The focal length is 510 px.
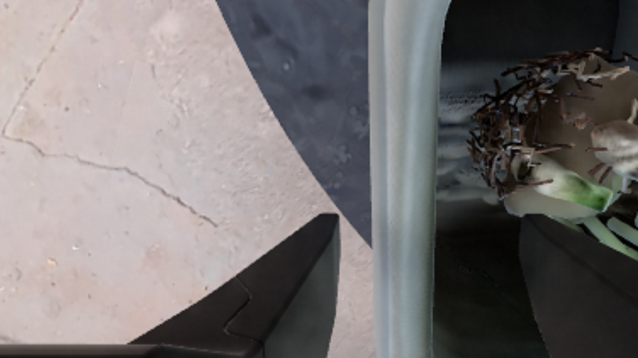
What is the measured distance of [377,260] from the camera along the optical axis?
0.391ft

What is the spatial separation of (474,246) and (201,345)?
169 mm

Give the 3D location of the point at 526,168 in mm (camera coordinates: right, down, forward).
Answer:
(62, -3, 143)

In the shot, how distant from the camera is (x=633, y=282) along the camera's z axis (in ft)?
0.229

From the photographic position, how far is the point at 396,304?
0.384 ft

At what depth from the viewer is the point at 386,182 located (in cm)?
10.5

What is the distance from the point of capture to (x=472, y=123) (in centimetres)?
23.8

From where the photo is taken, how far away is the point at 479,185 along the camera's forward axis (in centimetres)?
25.0

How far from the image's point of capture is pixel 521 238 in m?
0.105

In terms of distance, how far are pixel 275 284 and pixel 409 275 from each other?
0.047 metres

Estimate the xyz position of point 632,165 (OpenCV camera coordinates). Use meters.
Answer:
(0.083, -0.004, 0.125)

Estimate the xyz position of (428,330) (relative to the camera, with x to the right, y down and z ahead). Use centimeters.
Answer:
(2.7, 3.6, 12.1)

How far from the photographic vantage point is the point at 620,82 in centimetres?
13.7

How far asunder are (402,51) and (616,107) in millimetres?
81

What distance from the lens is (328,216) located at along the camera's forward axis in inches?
4.16
